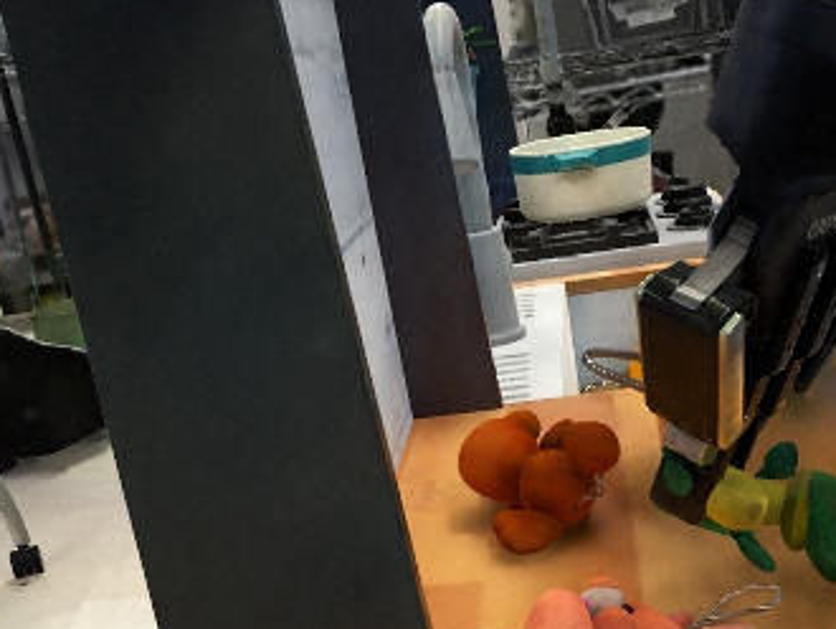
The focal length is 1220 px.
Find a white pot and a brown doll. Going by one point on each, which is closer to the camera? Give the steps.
White pot: pixel (553, 191), depth ~ 103.7 cm
Brown doll: pixel (538, 490), depth ~ 50.4 cm
Comparison: 50.4 < 103.7
Answer: brown doll
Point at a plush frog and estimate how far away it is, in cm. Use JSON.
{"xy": [822, 503], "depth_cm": 41.2}
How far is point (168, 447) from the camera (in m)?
0.35
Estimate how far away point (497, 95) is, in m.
1.26
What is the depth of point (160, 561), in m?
0.36
